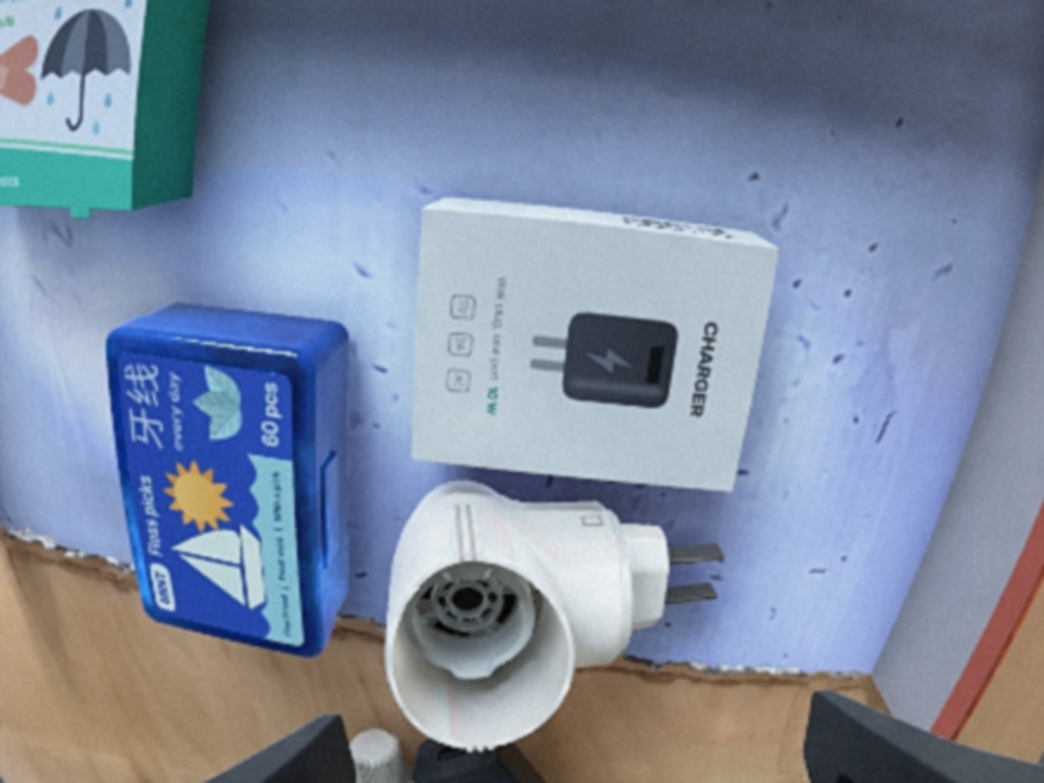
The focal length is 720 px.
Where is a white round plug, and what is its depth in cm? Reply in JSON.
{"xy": [472, 668], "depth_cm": 15.7}
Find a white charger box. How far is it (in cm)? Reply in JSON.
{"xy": [557, 338], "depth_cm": 14.7}
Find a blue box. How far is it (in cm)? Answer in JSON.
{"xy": [215, 501], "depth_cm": 15.3}
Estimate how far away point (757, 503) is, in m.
0.188
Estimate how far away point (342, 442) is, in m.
0.175
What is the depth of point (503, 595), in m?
0.165
